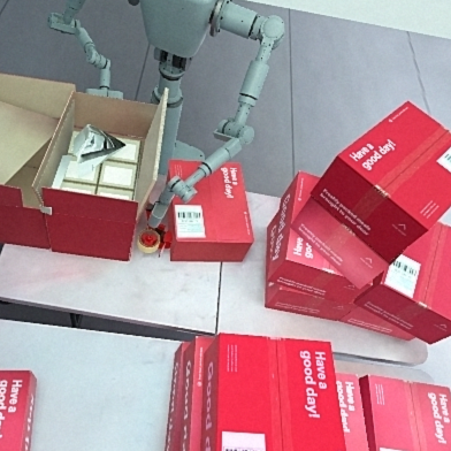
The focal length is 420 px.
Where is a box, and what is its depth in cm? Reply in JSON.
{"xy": [89, 181], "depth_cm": 154.6}
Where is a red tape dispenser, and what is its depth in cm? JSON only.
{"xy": [160, 237], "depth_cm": 178.1}
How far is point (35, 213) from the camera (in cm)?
148.9
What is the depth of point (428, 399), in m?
1.454
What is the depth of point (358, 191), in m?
1.199
